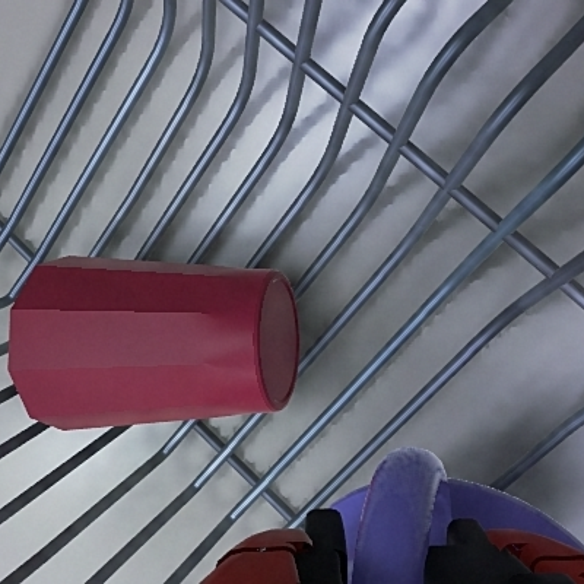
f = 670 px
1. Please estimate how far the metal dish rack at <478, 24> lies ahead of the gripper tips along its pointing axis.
Looks like 3.2 centimeters.
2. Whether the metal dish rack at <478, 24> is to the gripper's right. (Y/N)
Y
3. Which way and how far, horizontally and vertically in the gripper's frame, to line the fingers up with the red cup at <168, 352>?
Move 2.3 centimeters to the left and 1.1 centimeters up.
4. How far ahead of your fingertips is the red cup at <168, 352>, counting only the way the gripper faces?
5.4 centimeters along the approach axis.
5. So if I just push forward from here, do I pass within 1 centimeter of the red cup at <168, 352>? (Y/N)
N
